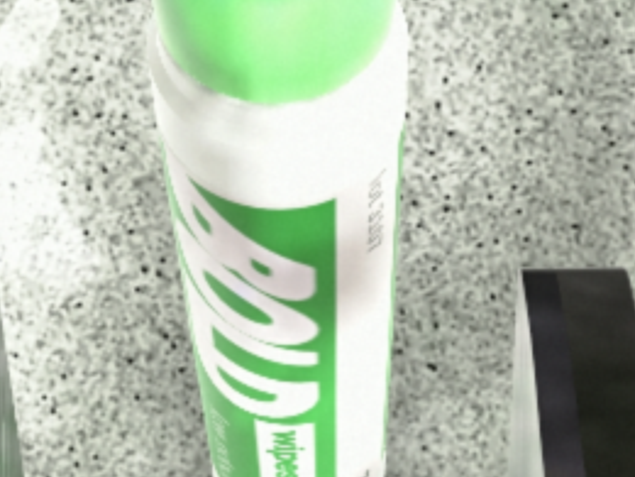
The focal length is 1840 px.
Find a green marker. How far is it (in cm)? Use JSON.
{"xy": [262, 174], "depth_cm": 12.3}
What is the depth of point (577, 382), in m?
0.113
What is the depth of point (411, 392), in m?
0.208
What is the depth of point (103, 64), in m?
0.196
